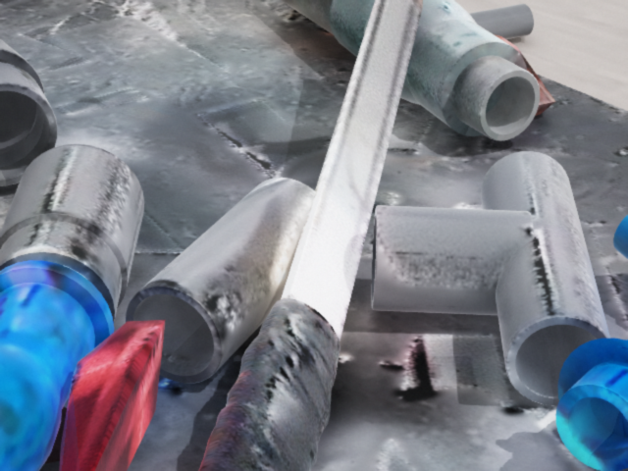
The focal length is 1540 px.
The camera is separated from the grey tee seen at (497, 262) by 37 centimetres.
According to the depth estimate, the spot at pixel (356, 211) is 39 centimetres from the camera.
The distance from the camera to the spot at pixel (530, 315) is 34 centimetres.
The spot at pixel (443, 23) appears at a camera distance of 48 centimetres.
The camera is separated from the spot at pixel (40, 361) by 31 centimetres.
